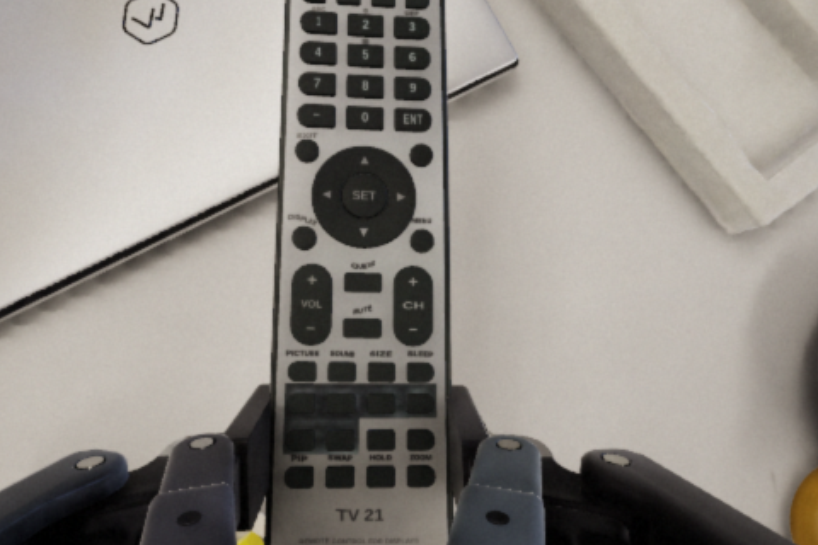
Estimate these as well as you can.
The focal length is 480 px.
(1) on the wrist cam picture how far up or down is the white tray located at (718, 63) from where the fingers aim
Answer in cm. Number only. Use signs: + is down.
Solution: -14.8
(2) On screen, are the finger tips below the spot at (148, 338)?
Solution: yes
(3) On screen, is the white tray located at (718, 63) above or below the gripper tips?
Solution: above
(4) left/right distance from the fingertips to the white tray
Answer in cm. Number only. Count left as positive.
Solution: -19.8
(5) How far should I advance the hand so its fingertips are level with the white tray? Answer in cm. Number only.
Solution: 14.5
